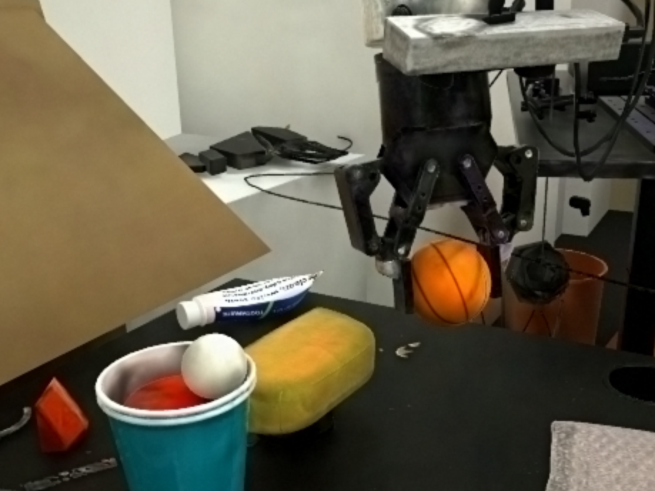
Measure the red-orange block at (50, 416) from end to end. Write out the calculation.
Physical size ≈ 4.7 cm
Edge pixels: (38, 401), (73, 445)
Size in the image = √((73 - 38)² + (445 - 401)²) = 56 px
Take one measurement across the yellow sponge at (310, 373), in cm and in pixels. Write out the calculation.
Physical size ≈ 11.3 cm
Edge pixels: (306, 312), (315, 442)
Size in the image = √((315 - 306)² + (442 - 312)²) = 130 px
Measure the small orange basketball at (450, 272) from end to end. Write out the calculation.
Physical size ≈ 5.9 cm
Edge pixels: (450, 239), (450, 326)
Size in the image = 326 - 239 = 87 px
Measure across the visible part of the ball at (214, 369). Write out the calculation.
Physical size ≈ 3.9 cm
Edge pixels: (214, 333), (214, 399)
Size in the image = 399 - 333 = 66 px
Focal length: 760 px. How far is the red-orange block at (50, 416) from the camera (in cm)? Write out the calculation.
Depth = focal length × physical size / size in the image = 760 × 4.7 / 56 = 63.8 cm
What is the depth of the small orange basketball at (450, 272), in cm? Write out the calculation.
Depth = focal length × physical size / size in the image = 760 × 5.9 / 87 = 51.5 cm
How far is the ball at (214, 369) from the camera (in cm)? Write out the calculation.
Depth = focal length × physical size / size in the image = 760 × 3.9 / 66 = 44.9 cm
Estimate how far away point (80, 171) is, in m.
0.84
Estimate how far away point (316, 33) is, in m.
1.74
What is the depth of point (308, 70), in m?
1.78
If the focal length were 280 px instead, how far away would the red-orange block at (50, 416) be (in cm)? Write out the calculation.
Depth = focal length × physical size / size in the image = 280 × 4.7 / 56 = 23.5 cm
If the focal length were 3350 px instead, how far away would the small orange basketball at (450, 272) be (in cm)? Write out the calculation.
Depth = focal length × physical size / size in the image = 3350 × 5.9 / 87 = 227.2 cm
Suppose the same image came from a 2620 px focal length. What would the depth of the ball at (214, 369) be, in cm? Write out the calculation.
Depth = focal length × physical size / size in the image = 2620 × 3.9 / 66 = 154.8 cm
